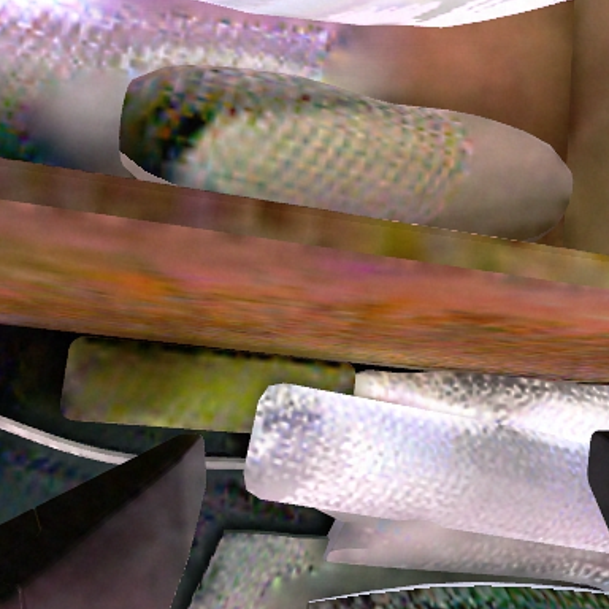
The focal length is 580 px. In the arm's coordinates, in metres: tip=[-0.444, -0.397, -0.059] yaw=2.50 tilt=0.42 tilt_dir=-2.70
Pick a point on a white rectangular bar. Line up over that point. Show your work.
White rectangular bar: at (383, 463)
Going straight down, the gripper lands at: (368, 445)
Gap right in the image ~ 0.003 m
Gap up in the image ~ -0.004 m
Image right, in the arm's axes = (cos(yaw), sin(yaw)) = (cos(2.50), sin(2.50)) = (-0.801, 0.598)
Image up, in the arm's axes = (-sin(yaw), cos(yaw)) = (-0.598, -0.801)
Move = gap right * image right + gap up * image up = 0.003 * (-0.801, 0.598) + (-0.004) * (-0.598, -0.801) = (0.000, 0.005) m
New position = tip + move = (-0.444, -0.397) + (0.000, 0.005) = (-0.444, -0.392) m
Distance to move = sqrt(0.000**2 + 0.005**2) = 0.005 m
Lined up before moving (within 0.02 m)? 0.005 < 0.02, so yes
